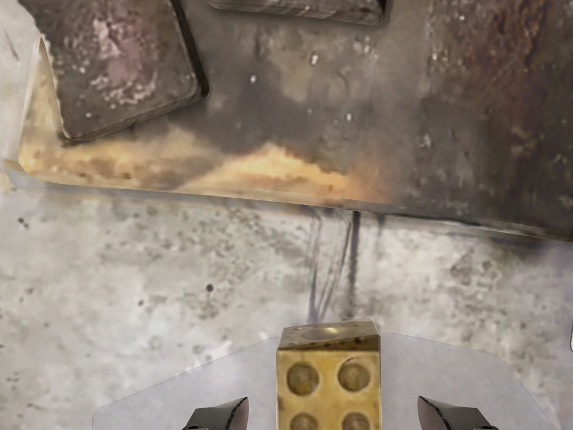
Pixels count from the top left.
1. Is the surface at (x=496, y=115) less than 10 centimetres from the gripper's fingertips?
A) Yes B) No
B
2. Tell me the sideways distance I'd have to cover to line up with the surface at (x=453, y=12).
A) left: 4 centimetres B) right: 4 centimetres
B
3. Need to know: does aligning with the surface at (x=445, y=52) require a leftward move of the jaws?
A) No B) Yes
A
